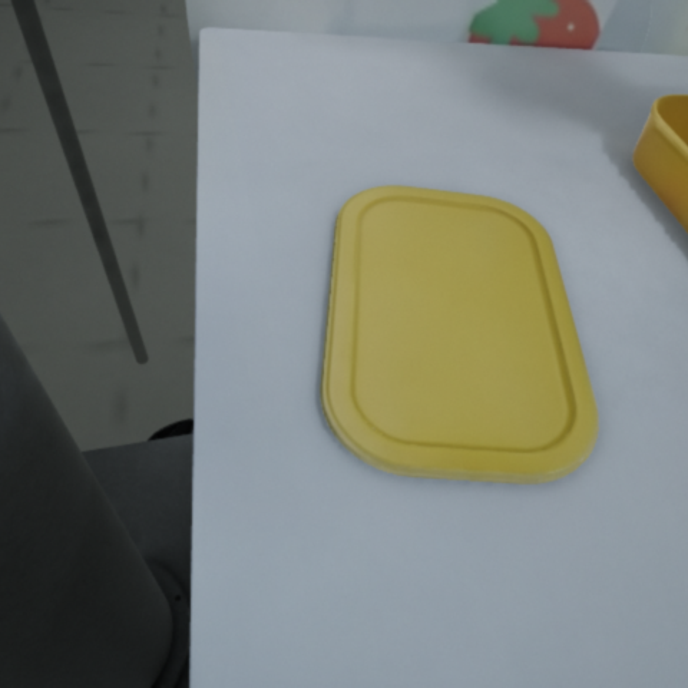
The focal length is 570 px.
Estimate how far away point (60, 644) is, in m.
0.387
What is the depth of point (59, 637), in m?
0.380
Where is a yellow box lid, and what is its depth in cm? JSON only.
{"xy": [467, 400], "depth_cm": 33.4}
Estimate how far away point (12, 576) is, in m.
0.305
